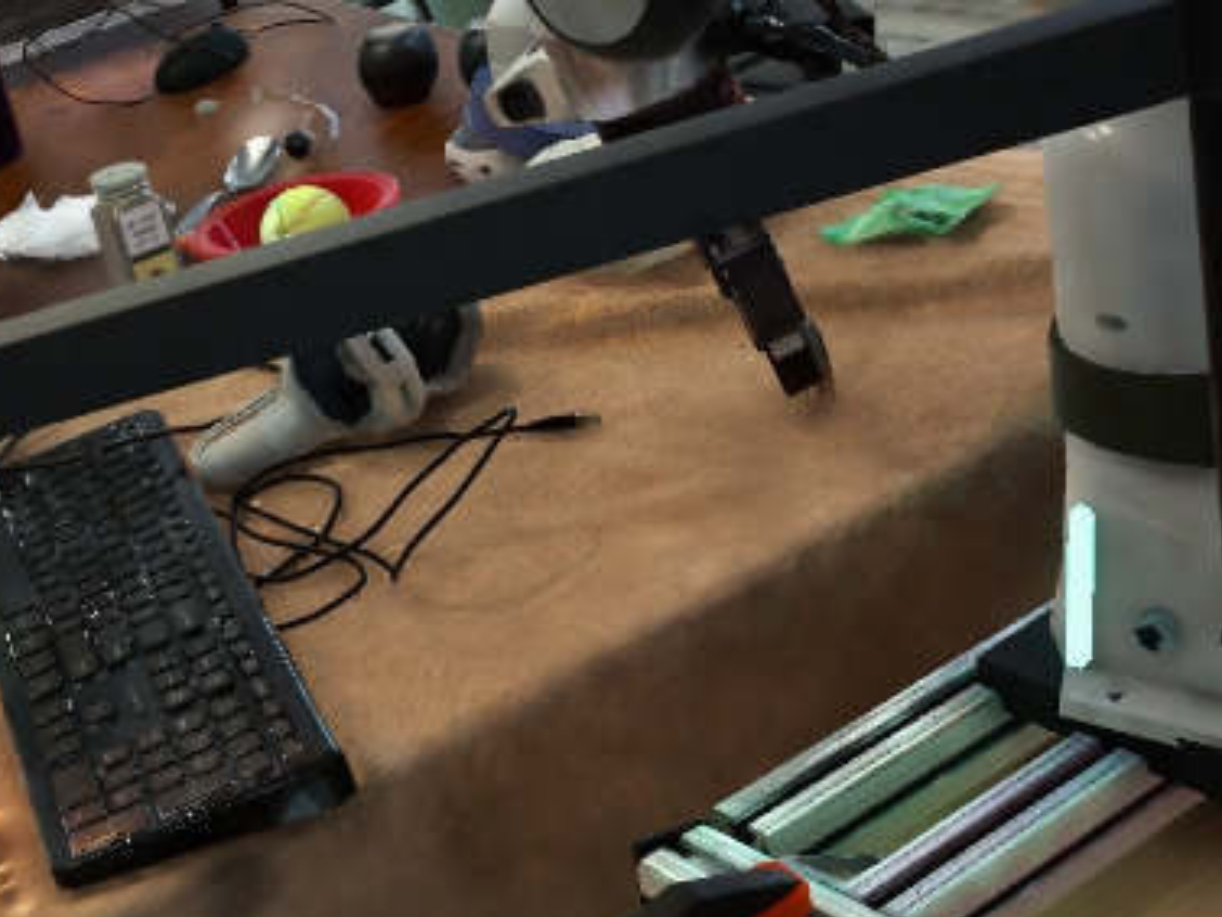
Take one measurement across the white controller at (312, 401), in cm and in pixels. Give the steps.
Physical span ≈ 13.9 cm
Opposite edges: (195, 443), (415, 366)
Span in pixels = √((415 − 195)² + (443 − 366)²) = 233 px
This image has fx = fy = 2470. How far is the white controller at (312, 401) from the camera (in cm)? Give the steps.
Distance from the camera = focal length × physical span / span in pixels = 2470 × 13.9 / 233 = 147.4 cm
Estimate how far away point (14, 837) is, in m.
1.131
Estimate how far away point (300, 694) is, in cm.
114.6
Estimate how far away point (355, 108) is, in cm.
200.2
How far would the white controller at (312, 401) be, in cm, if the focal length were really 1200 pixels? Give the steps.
Distance from the camera = focal length × physical span / span in pixels = 1200 × 13.9 / 233 = 71.6 cm
